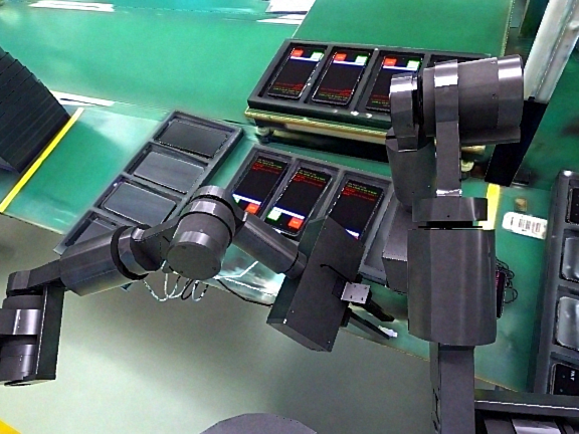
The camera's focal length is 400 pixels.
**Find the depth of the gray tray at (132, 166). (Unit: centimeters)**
90.3

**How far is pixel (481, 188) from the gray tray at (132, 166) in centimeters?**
72.7

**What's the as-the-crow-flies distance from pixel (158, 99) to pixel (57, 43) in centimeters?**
56.2

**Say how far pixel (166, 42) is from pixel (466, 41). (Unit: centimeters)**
83.8

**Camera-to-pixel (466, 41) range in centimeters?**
82.9

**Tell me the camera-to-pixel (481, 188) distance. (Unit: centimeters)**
74.4

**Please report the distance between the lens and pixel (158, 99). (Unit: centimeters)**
105.5

